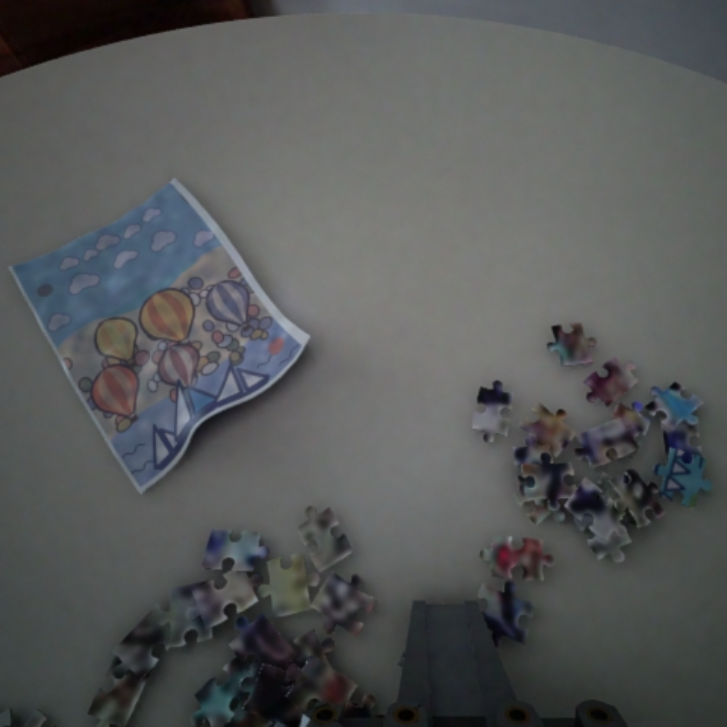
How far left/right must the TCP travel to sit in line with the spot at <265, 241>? Left: 8.5 centimeters
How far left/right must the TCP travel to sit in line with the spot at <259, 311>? Left: 8.1 centimeters
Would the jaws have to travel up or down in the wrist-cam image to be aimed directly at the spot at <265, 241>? Up
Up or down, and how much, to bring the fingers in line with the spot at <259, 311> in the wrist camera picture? Up: 11.5 centimeters
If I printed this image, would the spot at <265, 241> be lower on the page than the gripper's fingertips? No
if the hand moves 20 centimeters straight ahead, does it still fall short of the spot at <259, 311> No
